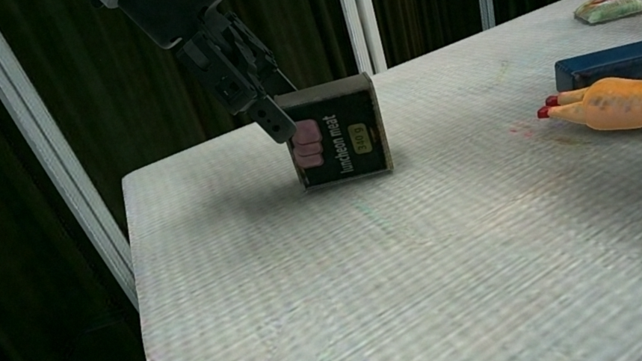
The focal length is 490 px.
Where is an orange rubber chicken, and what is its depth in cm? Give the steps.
Location: (620, 110)
Opposite edges: (640, 79), (640, 127)
Size in the image = 127 − 79 = 48 px
Real size ≈ 3.9 cm
Depth = focal length × real size / size in the image = 490 × 3.9 / 48 = 39.8 cm
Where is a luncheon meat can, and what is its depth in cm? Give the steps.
Location: (339, 140)
Opposite edges: (321, 84), (347, 180)
Size in the image = √((347 − 321)² + (180 − 84)²) = 99 px
Real size ≈ 9.1 cm
Depth = focal length × real size / size in the image = 490 × 9.1 / 99 = 45.0 cm
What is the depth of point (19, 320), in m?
0.84
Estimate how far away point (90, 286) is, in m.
0.92
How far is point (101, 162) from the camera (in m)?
0.89
